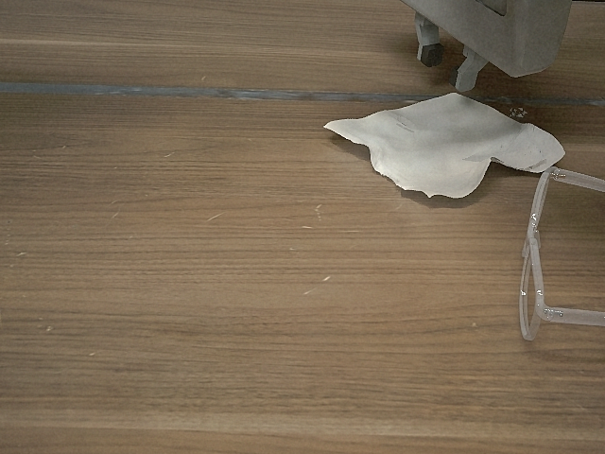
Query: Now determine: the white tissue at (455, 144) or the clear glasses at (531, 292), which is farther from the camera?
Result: the white tissue
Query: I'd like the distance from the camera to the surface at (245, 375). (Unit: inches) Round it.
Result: 15 in
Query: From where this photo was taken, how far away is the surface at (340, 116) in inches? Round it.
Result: 24 in
